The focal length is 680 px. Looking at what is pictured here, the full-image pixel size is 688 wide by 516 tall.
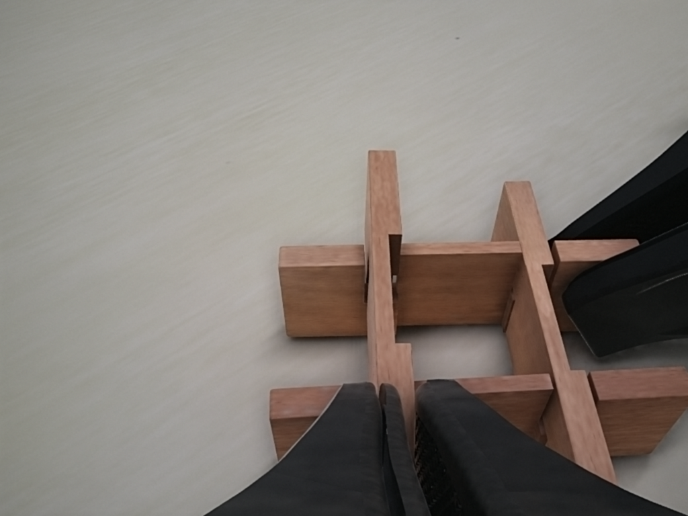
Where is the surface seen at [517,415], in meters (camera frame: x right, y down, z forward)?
(0.032, 0.029, 0.126)

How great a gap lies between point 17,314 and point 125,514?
0.195 feet

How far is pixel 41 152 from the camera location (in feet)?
0.656

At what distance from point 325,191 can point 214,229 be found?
0.032 m

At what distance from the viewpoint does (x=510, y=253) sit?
0.455 ft

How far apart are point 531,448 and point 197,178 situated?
14.1 cm

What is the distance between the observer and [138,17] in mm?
247

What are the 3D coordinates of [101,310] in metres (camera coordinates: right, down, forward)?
(-0.058, 0.013, 0.162)

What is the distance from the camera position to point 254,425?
0.468ft

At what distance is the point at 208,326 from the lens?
159 mm

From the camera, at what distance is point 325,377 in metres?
0.150

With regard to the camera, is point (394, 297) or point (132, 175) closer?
point (394, 297)

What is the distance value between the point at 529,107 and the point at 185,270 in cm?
11.6

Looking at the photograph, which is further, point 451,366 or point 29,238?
point 29,238

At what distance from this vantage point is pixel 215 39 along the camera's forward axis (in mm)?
237

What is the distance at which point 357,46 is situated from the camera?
0.766ft
